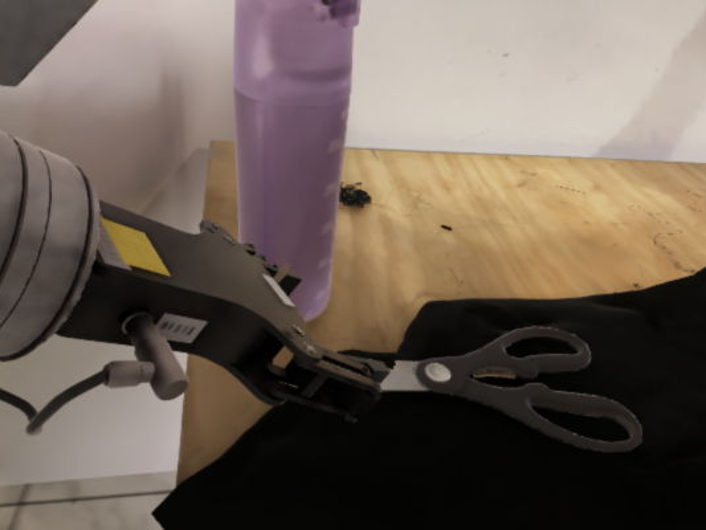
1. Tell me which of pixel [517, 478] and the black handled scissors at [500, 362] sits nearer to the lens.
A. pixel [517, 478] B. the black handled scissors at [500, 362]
A
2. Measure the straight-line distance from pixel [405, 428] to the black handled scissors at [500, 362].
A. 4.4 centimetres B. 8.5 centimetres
B
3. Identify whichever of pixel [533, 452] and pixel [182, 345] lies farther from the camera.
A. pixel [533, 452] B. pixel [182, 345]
A
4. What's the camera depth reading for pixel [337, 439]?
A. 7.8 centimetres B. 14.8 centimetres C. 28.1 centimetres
C
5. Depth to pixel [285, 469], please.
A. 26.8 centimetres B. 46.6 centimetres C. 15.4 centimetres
A
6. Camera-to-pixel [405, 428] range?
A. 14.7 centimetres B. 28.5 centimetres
B
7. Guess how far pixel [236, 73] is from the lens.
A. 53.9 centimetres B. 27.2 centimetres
B
